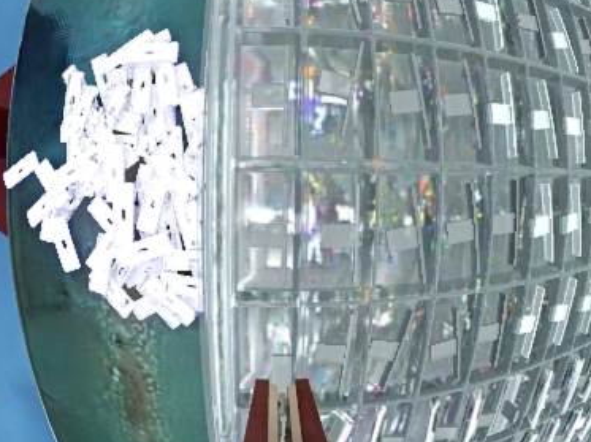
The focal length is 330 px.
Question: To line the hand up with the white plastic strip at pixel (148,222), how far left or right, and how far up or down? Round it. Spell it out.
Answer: left by seven centimetres and up by four centimetres

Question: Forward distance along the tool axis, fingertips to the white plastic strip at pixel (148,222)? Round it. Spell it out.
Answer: eleven centimetres

